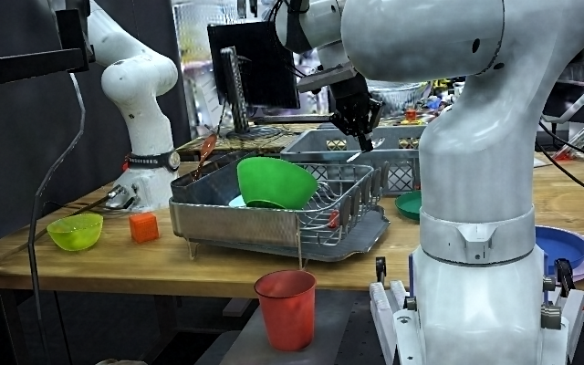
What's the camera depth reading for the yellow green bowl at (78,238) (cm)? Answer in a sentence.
The scene depth at the yellow green bowl at (78,238) is 130.0 centimeters.
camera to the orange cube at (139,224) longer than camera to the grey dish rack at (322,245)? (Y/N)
Y
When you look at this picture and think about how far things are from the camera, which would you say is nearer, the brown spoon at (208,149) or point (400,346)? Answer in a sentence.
Between the brown spoon at (208,149) and point (400,346), the one closer to the camera is point (400,346).
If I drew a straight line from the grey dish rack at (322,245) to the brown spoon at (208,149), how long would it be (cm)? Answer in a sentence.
The brown spoon at (208,149) lies at a distance from the grey dish rack at (322,245) of about 37.1 centimeters.
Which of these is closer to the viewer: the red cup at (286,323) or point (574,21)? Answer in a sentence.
Between the red cup at (286,323) and point (574,21), the lens is nearest to point (574,21).
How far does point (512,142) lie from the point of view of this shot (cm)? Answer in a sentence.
In this image, the depth of point (512,142) is roughly 56.4 centimeters.
